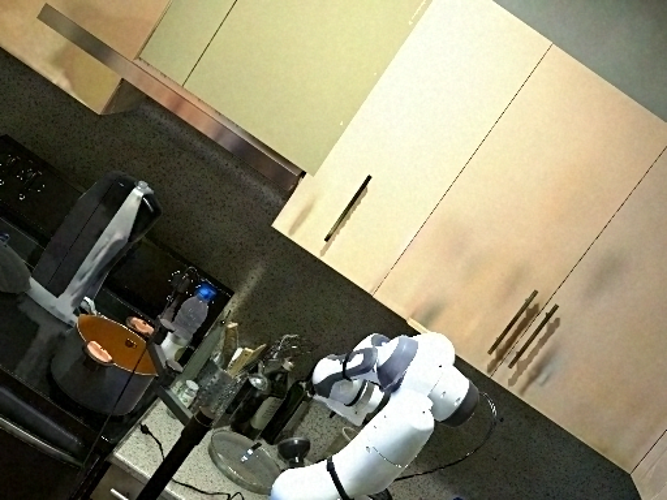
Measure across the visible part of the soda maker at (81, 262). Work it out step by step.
Physical size: about 42.7 cm
Edges: (49, 312), (137, 179)
Apparent size = sqrt((137 - 49)^2 + (312 - 179)^2) = 159 px
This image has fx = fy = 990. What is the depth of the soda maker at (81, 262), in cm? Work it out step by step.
Distance from the camera = focal length * physical size / apparent size = 990 * 42.7 / 159 = 265.9 cm
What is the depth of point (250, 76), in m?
2.451
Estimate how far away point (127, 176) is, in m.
2.604
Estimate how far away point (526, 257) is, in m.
2.460
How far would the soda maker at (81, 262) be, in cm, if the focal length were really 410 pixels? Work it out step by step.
Distance from the camera = focal length * physical size / apparent size = 410 * 42.7 / 159 = 110.1 cm
